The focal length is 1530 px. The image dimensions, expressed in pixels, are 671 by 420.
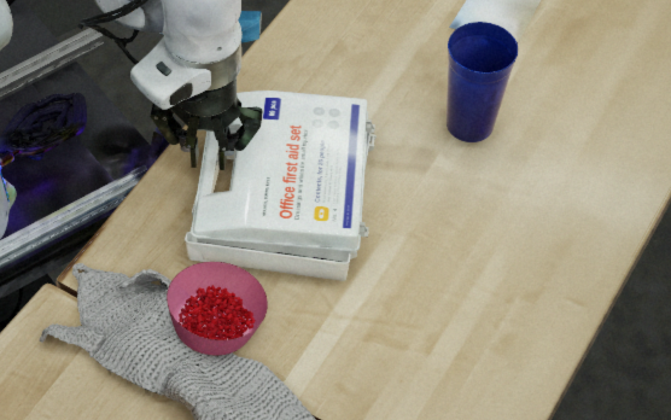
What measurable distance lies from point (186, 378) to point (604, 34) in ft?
2.683

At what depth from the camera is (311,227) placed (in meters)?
1.846

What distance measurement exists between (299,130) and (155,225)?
218 mm

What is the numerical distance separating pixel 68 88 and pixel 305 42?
377 millimetres

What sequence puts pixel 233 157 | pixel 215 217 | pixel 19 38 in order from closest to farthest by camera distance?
1. pixel 215 217
2. pixel 233 157
3. pixel 19 38

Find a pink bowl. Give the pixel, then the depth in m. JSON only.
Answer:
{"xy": [249, 285], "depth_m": 1.838}

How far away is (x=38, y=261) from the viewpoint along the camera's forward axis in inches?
81.10

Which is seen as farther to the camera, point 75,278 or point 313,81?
point 313,81

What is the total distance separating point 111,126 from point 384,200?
471 mm

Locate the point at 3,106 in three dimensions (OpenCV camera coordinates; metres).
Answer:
(-0.481, -0.149, 2.208)

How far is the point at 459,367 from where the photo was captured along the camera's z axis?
1815 millimetres

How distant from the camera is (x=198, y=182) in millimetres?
1968

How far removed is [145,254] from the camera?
189.7cm

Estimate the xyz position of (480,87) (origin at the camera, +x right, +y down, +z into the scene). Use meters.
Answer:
(0.183, -0.154, 1.925)

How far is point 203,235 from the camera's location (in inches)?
73.22

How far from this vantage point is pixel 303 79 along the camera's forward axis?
2084mm

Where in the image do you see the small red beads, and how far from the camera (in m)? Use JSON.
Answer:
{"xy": [222, 303], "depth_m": 1.842}

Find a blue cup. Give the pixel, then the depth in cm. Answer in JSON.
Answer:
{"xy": [478, 91], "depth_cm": 193.1}

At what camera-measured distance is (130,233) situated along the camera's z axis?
1.915 m

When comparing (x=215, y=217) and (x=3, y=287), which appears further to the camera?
(x=3, y=287)

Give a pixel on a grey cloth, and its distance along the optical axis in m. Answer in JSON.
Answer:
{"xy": [161, 359], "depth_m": 1.778}
